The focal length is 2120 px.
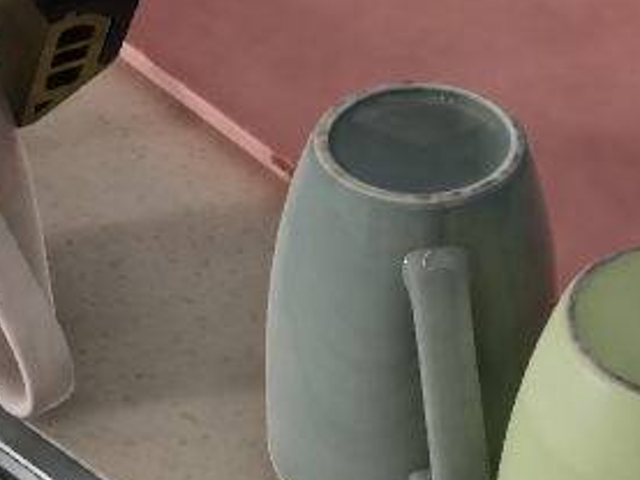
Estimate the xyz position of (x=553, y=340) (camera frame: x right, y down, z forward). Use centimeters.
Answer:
(5.2, 2.2, 47.3)

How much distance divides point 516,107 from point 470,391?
21.9cm

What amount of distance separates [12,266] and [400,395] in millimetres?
107

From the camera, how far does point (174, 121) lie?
0.710 meters

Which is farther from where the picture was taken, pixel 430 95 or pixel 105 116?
pixel 105 116

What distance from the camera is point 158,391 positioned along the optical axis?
60.6cm

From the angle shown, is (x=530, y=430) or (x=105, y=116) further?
(x=105, y=116)

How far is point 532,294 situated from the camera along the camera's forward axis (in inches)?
20.83

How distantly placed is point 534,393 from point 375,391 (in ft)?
0.203

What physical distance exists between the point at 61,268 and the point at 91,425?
0.234 ft

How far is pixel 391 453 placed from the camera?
54.0 cm

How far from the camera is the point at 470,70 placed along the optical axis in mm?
727

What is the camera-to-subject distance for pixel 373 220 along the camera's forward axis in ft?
1.672

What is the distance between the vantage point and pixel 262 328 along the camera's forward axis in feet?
2.058

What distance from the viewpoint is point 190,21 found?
751mm

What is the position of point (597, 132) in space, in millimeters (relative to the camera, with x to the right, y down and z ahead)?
(91, -35, 698)
